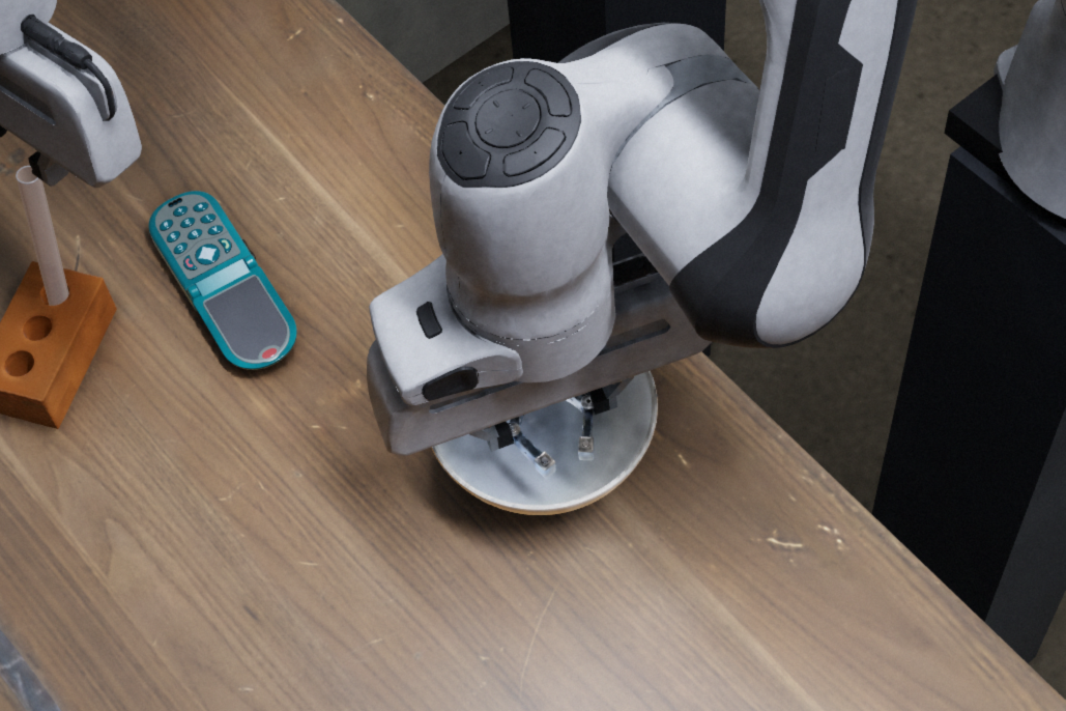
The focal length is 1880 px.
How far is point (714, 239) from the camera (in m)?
0.882
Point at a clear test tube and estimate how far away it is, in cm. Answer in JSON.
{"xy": [46, 254], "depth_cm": 121.0}
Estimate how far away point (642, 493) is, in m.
1.168
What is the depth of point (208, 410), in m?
1.235
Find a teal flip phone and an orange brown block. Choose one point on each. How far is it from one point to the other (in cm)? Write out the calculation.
Teal flip phone: at (235, 308), depth ≈ 125.2 cm
Orange brown block: at (56, 358), depth ≈ 122.3 cm
Offset across the image ≈ 11.9 cm
Depth offset = 125.2 - 122.3 = 2.9 cm
Distance = sqrt(offset across the image^2 + depth offset^2) = sqrt(11.9^2 + 2.9^2) = 12.2 cm
